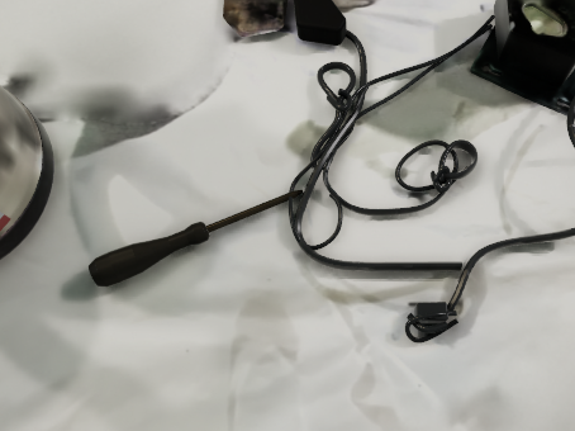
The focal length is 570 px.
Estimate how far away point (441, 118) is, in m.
0.471
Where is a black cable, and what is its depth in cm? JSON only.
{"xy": [428, 312], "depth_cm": 40.1}
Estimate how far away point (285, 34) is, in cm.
50.2
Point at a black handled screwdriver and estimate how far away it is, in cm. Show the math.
Pixel: (136, 256)
Edges: (91, 277), (294, 190)
Size in the image = sqrt((294 - 91)^2 + (277 - 190)^2) = 221 px
Physical size: about 15.8 cm
Distance from the camera = focal length * physical size / size in the image = 570 * 15.8 / 221 = 40.8 cm
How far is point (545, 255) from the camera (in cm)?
42.9
